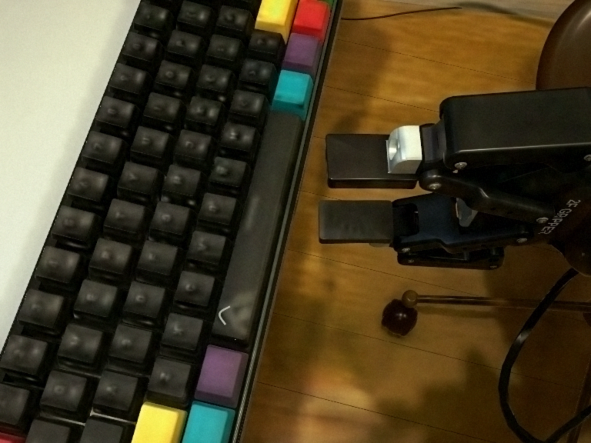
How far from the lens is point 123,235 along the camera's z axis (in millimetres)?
284

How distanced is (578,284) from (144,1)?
3.205ft

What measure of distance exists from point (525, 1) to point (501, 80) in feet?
0.574

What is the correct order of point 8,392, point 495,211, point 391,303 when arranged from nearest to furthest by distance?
point 8,392 < point 495,211 < point 391,303

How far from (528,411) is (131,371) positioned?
894mm

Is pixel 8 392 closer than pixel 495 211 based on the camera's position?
Yes

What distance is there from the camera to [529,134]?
24.4cm

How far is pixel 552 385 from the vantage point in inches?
40.78

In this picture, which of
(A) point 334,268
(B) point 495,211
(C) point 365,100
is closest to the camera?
(B) point 495,211

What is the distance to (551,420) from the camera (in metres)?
1.015

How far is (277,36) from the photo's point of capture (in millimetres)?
331

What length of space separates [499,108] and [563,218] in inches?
3.33

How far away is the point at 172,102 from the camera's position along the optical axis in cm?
30.9

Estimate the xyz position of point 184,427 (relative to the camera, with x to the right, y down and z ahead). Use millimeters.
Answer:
(-45, 84, 267)

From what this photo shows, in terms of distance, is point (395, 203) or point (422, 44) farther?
point (422, 44)

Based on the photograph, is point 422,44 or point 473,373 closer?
point 473,373

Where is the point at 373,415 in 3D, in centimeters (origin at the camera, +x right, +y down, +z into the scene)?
(12.0, 29.9, 100.5)

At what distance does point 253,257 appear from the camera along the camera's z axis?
287 mm

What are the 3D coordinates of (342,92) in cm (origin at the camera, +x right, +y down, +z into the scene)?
(8.9, -24.3, 123.5)

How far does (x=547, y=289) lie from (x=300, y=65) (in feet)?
2.945

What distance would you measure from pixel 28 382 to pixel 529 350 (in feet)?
3.094

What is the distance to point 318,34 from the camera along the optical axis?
341 millimetres

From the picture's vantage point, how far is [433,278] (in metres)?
1.097
